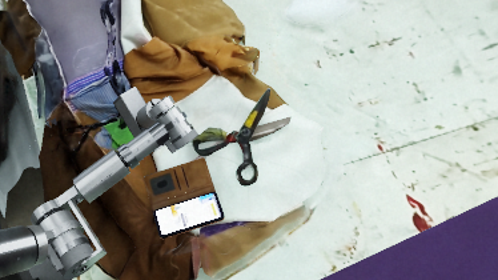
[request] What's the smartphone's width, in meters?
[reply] 0.16m
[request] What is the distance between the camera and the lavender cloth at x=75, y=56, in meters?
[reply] 1.67m
